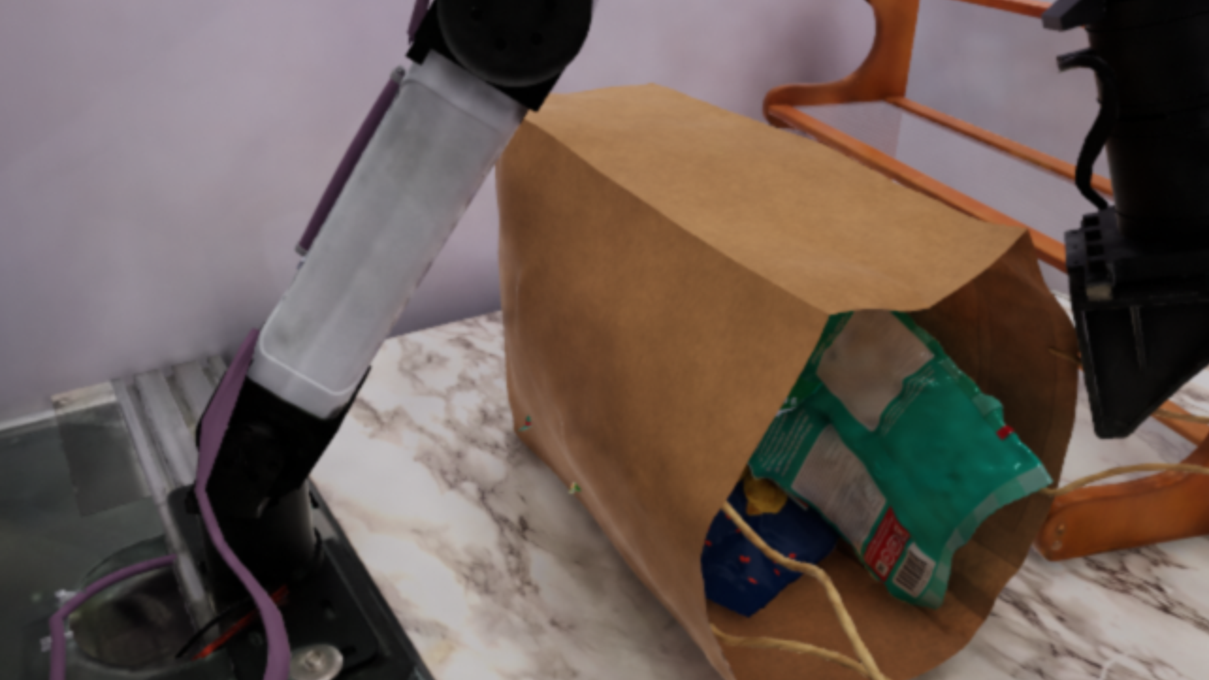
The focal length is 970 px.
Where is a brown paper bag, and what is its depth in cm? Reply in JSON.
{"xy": [686, 285], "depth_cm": 44.3}
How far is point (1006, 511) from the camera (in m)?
0.50
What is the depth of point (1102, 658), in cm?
50.8
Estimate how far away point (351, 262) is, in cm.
46.2
